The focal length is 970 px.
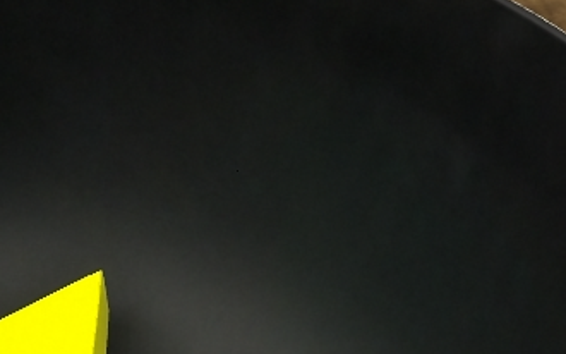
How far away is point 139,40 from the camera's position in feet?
0.449

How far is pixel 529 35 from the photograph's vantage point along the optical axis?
0.110 meters

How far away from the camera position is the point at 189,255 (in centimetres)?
14.2

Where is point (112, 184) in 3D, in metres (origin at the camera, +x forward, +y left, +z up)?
(0.144, 0.025, -0.001)

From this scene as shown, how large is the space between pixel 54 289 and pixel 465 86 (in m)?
0.067

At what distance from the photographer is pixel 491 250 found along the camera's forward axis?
120 millimetres

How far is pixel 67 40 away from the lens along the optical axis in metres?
0.138

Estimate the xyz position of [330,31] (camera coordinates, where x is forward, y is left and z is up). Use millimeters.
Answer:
(127, -6, 18)

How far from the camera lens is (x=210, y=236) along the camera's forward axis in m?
0.141

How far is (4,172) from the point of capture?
144 millimetres

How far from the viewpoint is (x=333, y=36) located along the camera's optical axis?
127mm

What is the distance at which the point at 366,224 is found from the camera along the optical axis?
0.132m

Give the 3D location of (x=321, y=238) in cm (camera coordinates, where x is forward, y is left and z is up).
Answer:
(13.5, -0.5, -0.9)
